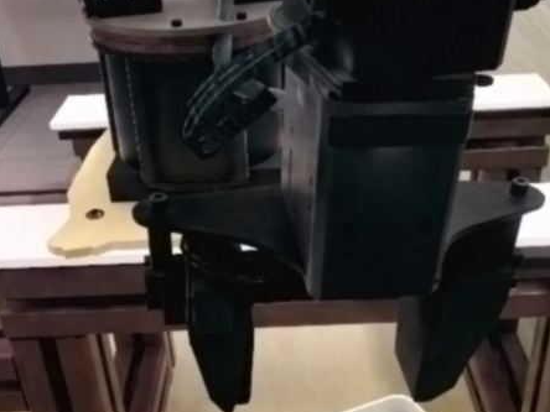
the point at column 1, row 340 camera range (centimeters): 39
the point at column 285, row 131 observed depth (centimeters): 18
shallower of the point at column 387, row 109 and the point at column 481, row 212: point at column 387, row 109
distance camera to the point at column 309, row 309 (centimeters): 36
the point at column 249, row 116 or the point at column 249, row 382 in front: point at column 249, row 116
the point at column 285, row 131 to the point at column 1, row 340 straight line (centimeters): 27
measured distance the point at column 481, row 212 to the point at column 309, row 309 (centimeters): 19
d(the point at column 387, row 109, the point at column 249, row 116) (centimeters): 4
